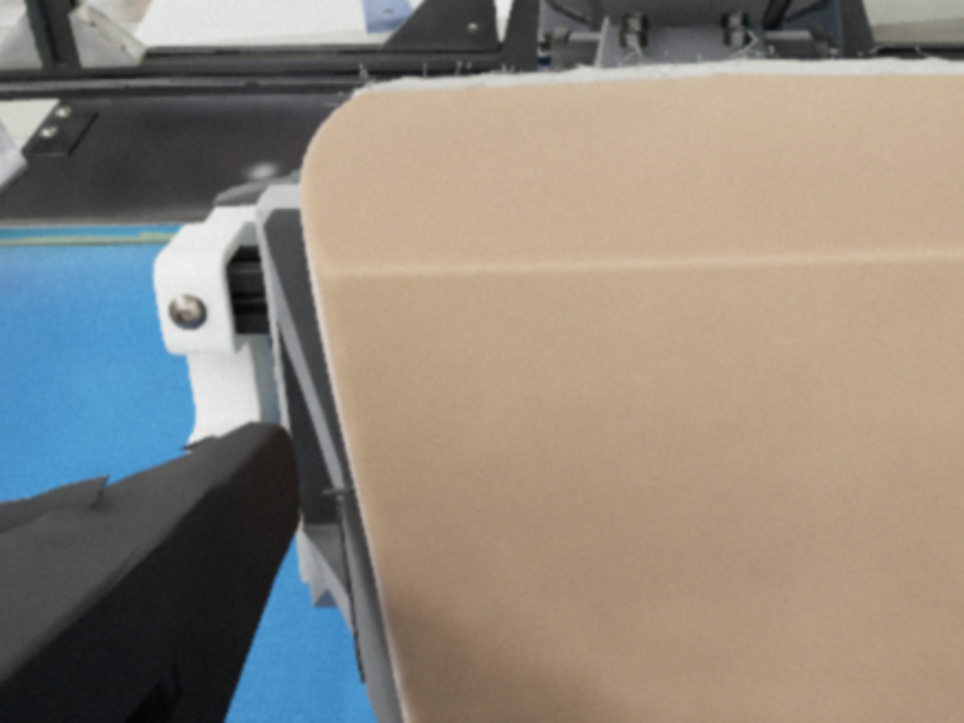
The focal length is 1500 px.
With a tolerance of 0.02 m, is the gripper pointed at point (396, 117)? Answer yes or no. -> no
How much reach is still needed along the approach axis to get level with point (396, 117)? In m, please. -> about 0.012 m
